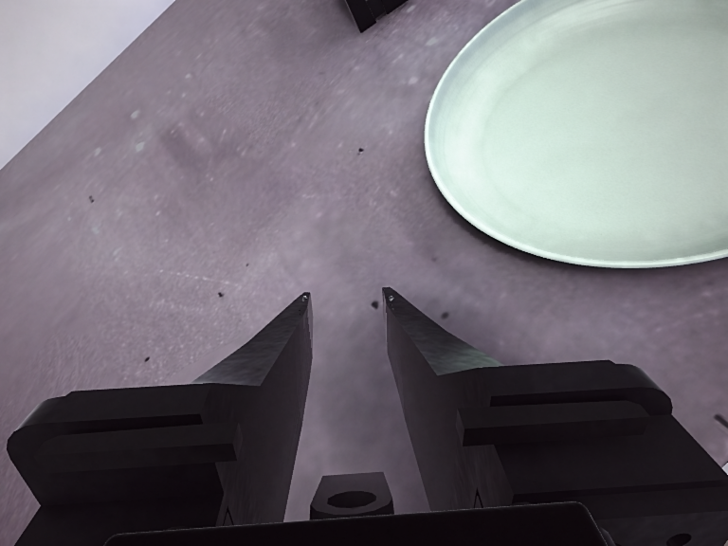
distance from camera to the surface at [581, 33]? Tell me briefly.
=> It's roughly 25.1 centimeters from the lens.
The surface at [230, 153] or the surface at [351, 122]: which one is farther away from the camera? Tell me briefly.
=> It's the surface at [230, 153].
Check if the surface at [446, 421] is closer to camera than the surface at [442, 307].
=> Yes
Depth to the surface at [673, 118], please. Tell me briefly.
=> It's 20.5 centimeters away.
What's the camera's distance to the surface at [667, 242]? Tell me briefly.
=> Close to 17.9 centimeters.
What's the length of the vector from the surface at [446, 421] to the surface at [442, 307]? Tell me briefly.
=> Somewhere around 14.0 centimeters.
